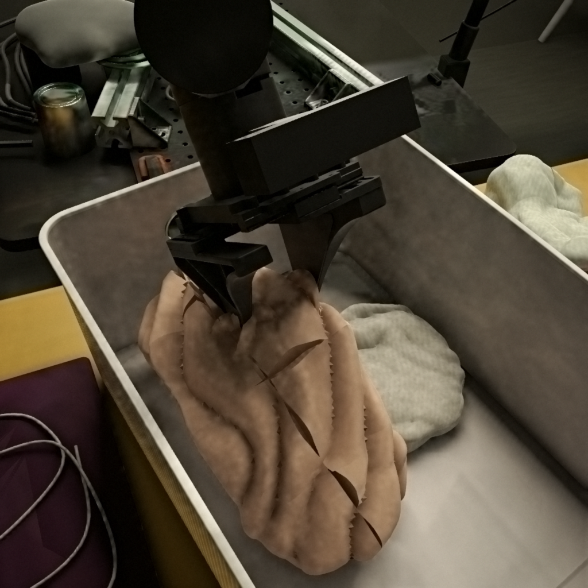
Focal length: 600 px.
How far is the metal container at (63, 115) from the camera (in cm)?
64.7
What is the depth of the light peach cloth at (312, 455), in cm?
38.5
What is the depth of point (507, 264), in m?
0.449
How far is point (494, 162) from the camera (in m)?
0.735
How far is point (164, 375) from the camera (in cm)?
40.5
